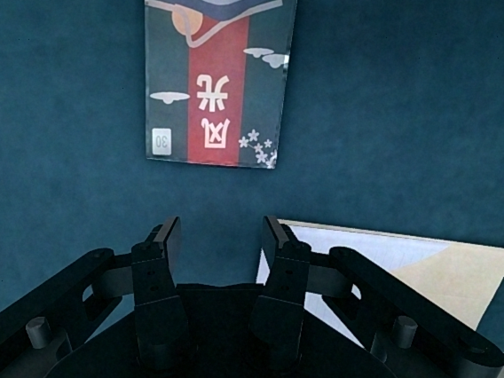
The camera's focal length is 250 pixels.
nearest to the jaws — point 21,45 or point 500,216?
point 21,45
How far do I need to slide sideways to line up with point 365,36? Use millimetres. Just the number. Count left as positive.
-98
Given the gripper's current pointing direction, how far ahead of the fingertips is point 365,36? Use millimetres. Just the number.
69
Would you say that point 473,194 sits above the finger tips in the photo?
yes
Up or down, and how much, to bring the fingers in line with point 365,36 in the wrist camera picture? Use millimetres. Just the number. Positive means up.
118
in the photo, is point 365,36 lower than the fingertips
no
